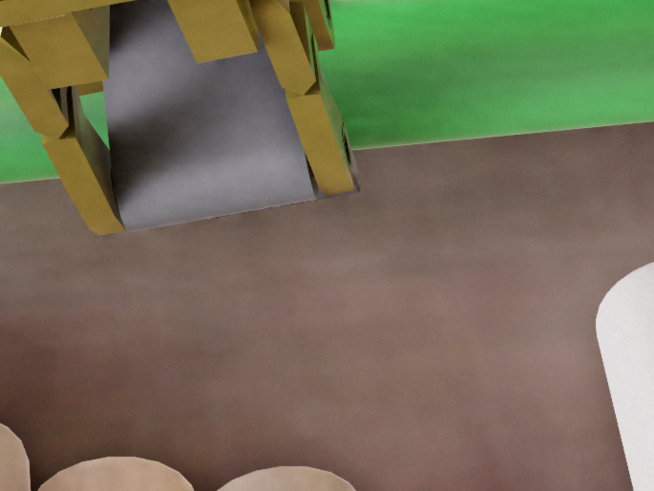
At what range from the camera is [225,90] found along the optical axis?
33.8 cm

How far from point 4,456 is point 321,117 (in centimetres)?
8.5

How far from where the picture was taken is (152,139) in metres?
0.338

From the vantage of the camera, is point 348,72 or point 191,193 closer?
point 191,193

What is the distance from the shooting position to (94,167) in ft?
1.081

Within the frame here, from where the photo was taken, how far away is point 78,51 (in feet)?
0.976

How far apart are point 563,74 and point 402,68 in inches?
0.94

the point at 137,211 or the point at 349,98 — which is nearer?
the point at 137,211

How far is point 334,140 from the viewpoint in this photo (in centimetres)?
32.7

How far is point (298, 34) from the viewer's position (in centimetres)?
31.3

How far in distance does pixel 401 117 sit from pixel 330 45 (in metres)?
0.062

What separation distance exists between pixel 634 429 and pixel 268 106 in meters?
0.069

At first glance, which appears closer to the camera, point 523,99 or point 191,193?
point 191,193

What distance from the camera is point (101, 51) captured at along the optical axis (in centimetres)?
30.4

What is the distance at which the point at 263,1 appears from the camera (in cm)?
29.7

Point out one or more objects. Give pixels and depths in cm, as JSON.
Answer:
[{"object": "green candle", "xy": [418, 38], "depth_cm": 40.4}]

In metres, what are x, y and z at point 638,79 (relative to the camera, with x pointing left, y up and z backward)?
(-0.046, 0.024, -0.408)

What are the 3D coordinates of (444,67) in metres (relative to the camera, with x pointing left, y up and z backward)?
(-0.017, 0.026, -0.404)
